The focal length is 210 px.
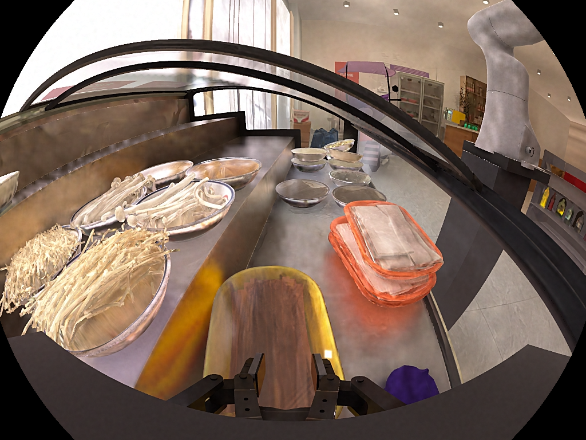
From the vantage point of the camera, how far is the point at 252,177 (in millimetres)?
343

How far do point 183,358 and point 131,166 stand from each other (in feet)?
1.28

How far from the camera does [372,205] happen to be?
1.271 ft

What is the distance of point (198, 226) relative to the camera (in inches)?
7.80

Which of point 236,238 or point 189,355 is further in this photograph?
point 236,238

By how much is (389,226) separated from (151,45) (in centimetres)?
38.3

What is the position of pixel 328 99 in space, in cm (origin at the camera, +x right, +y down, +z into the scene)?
(4.1, -13.7, 21.4)

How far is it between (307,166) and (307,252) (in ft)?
1.42

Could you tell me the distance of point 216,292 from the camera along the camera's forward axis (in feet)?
0.74

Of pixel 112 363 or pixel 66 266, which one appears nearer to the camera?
pixel 112 363

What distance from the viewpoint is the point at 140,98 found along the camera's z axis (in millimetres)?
592

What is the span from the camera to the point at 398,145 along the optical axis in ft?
1.09

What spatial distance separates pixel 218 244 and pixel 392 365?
0.805 feet

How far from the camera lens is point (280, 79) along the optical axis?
0.21m

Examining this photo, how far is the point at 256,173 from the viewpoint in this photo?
1.143ft

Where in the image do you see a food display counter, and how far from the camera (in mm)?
(284, 83), 210 mm

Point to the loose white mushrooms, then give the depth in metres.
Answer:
(116, 195), 0.230 metres

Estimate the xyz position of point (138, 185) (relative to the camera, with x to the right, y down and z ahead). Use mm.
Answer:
(-216, -48, 243)

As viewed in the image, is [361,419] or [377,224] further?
[377,224]
